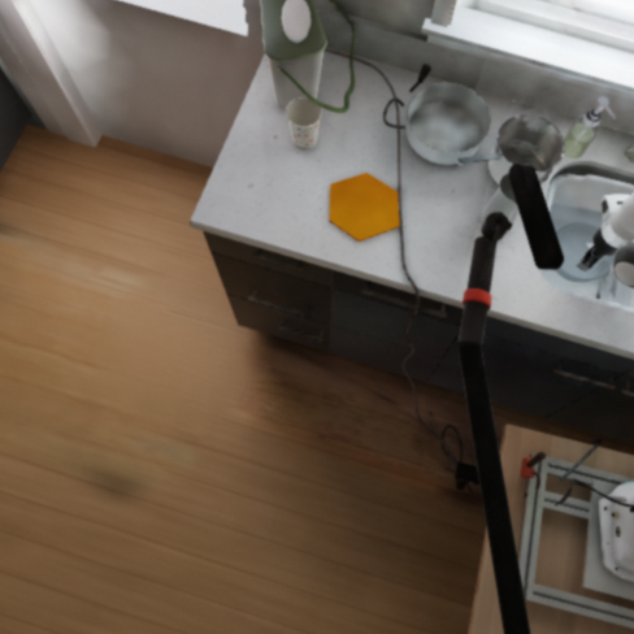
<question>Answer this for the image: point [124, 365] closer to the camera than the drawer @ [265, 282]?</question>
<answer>Nope</answer>
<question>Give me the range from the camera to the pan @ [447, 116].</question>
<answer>Roughly 164 centimeters</answer>
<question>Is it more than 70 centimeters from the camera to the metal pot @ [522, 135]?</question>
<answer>Yep</answer>
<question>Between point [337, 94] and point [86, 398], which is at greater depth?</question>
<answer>Point [86, 398]</answer>
